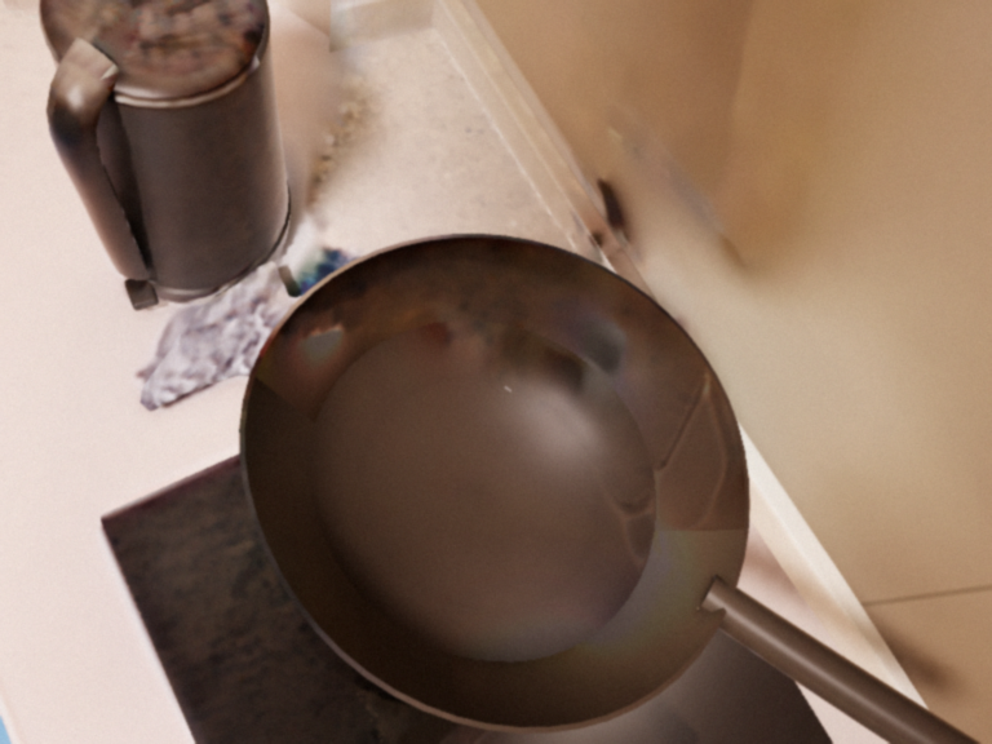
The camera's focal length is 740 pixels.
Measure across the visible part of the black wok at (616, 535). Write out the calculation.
True span ~ 26.7 cm
Edge pixels: (392, 695), (743, 445)
Span in the image = sqrt((743 - 392)**2 + (695 - 445)**2) = 431 px
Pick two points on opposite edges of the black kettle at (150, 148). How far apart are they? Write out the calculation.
True span ~ 15.1 cm
Edge pixels: (59, 159), (281, 133)
Span in the image = sqrt((281 - 59)**2 + (159 - 133)**2) = 224 px
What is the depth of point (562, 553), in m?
0.53
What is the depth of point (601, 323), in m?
0.53
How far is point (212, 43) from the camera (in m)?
0.43
